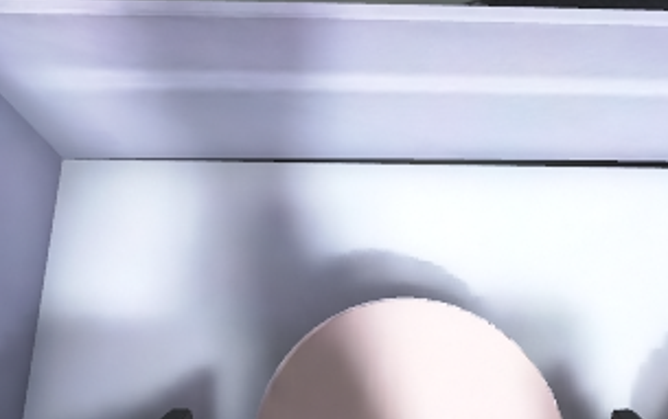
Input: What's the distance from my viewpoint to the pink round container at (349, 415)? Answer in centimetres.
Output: 12.0cm.
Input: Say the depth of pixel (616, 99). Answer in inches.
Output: 5.5in.
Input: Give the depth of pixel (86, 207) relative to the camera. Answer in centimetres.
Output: 16.8cm.
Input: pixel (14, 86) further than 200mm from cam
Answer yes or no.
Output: No.
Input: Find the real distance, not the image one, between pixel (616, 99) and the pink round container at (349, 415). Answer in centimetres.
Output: 7.6cm.
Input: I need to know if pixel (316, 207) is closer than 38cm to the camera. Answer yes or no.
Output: Yes.
